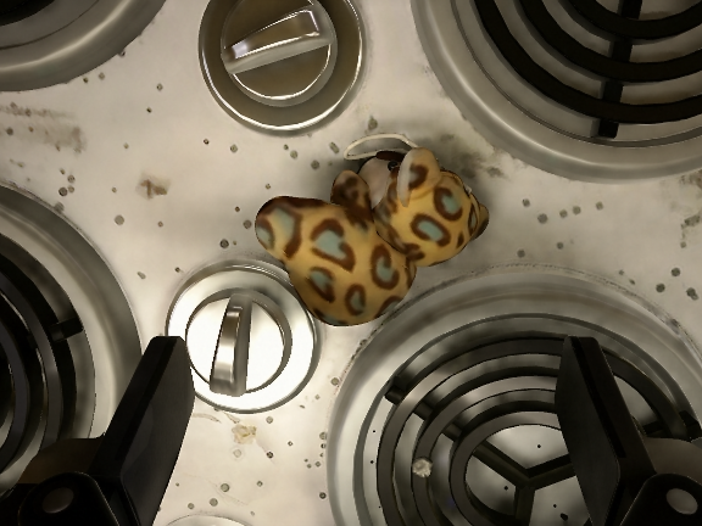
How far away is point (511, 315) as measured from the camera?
0.186 metres

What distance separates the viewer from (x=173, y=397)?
5.12 inches

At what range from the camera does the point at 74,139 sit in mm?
205

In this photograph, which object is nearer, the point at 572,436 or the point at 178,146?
the point at 572,436

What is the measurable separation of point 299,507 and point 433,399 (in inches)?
2.53

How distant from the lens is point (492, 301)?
18.5 cm

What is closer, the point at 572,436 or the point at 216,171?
the point at 572,436

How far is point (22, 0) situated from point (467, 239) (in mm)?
150

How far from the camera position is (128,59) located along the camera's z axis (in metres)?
0.199

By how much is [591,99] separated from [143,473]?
148mm

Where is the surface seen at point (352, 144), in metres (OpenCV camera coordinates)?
(0.001, -0.036, 0.180)

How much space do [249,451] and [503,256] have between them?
0.112 metres

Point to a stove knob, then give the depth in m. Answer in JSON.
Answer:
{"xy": [261, 63], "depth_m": 0.182}

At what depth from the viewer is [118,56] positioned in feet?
0.655

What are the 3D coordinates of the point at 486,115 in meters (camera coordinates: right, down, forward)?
(0.041, -0.045, 0.180)

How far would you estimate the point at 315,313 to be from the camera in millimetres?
171

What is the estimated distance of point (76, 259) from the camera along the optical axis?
0.662 ft

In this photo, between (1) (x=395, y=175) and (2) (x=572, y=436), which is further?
(1) (x=395, y=175)
